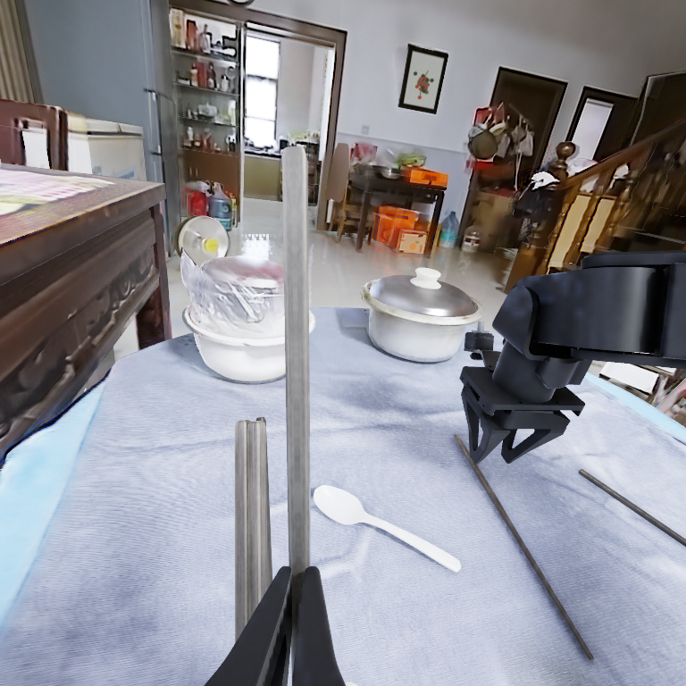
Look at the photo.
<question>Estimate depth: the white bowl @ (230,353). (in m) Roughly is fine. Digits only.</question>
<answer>0.50</answer>
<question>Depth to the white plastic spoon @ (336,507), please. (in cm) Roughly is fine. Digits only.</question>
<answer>37</answer>
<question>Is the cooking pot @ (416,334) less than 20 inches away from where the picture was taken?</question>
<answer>nope</answer>
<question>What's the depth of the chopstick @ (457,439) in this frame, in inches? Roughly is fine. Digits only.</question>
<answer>19</answer>
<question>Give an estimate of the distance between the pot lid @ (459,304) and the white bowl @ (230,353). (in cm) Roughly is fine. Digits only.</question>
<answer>39</answer>
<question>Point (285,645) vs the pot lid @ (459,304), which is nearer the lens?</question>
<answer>point (285,645)</answer>
